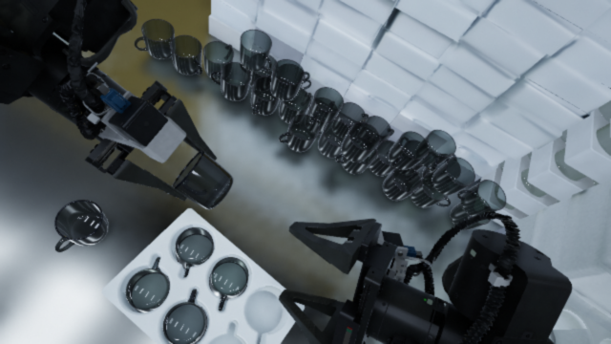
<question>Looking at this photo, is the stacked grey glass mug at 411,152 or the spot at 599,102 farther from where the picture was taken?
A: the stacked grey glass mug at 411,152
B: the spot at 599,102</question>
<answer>A</answer>
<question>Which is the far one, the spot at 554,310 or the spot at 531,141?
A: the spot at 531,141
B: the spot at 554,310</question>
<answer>A</answer>
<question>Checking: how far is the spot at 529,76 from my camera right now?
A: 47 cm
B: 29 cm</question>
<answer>A</answer>
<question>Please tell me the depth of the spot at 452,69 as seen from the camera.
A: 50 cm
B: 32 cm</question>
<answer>A</answer>
